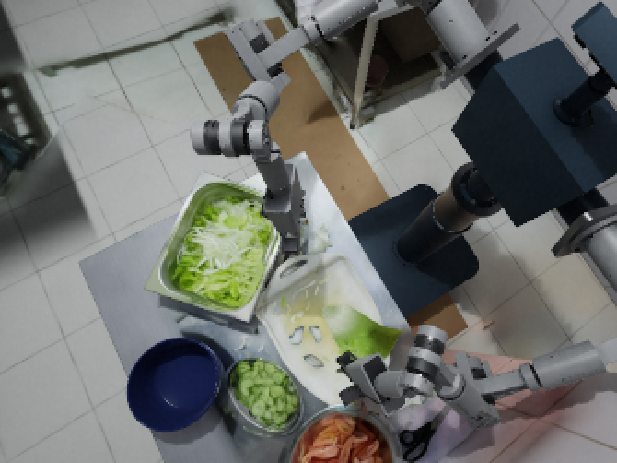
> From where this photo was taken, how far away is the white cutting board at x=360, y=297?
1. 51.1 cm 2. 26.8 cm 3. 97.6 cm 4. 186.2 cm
3
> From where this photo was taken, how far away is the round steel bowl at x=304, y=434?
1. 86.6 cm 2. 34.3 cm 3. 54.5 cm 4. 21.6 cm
1
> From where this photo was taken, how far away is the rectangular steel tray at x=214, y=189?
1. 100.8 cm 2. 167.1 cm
1
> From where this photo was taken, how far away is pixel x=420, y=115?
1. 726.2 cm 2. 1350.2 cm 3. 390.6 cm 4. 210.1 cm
4
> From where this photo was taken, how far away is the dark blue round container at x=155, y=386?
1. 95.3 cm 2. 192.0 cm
1
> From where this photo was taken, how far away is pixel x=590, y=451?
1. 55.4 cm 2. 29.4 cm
1
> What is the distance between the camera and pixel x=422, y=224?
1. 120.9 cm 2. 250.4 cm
1
